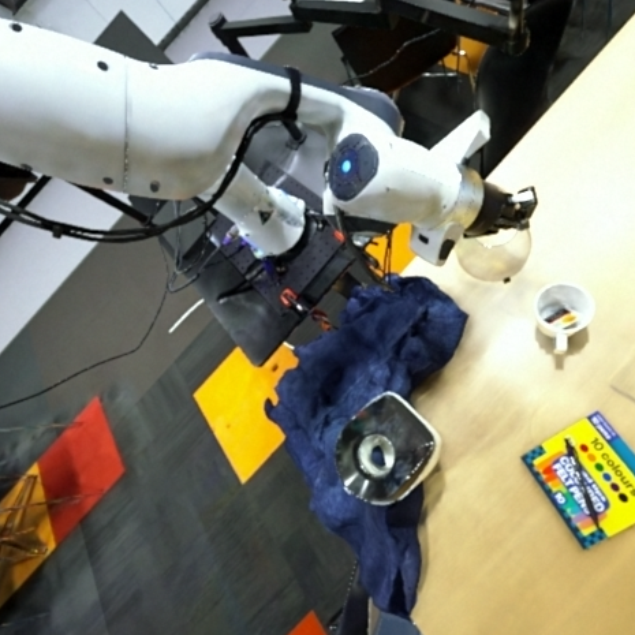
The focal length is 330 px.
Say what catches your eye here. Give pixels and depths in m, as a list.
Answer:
- clear lid (480, 256): 0.518 m
- white mug (563, 292): 0.557 m
- popcorn maker (359, 473): 0.525 m

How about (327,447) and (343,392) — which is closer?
(327,447)

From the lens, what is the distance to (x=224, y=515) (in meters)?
1.752

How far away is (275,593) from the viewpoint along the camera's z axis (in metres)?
1.503

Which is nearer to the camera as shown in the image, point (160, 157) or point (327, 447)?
point (160, 157)

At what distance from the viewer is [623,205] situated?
22.90 inches

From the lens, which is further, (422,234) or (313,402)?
(313,402)

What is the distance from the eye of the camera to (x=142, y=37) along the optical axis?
1194 mm

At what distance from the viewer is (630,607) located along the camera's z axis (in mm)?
438

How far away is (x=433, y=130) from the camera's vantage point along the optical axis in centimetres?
177.7

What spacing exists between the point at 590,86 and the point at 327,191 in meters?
0.801

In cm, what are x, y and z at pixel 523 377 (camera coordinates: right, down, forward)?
(42.6, 12.0, 60.1)

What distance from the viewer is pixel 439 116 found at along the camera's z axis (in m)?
1.785

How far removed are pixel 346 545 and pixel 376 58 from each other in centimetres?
195.6

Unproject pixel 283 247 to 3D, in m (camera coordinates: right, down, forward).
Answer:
(-0.061, -0.176, 0.861)

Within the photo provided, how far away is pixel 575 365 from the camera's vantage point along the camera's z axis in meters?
0.557

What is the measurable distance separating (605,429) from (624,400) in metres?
0.063

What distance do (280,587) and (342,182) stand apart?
174.3cm
